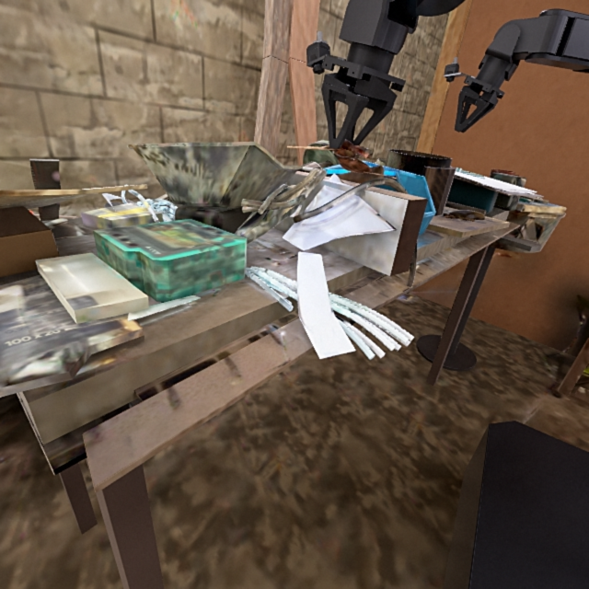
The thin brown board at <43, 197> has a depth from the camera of 0.31 m.
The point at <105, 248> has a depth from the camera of 0.35 m.
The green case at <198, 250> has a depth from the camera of 0.34 m.
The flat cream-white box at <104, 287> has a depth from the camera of 0.29 m.
